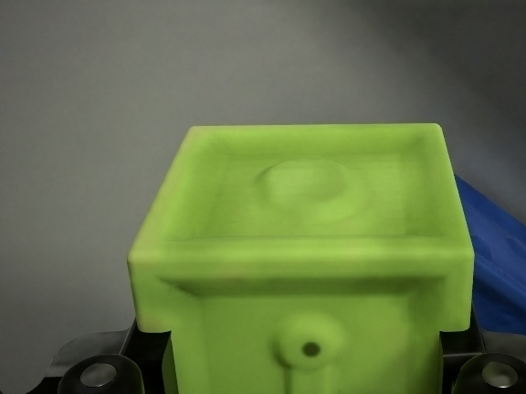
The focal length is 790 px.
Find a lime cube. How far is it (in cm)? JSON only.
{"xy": [363, 245], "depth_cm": 12.2}
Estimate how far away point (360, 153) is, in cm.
15.9
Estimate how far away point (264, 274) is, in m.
0.122
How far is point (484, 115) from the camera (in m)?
0.257
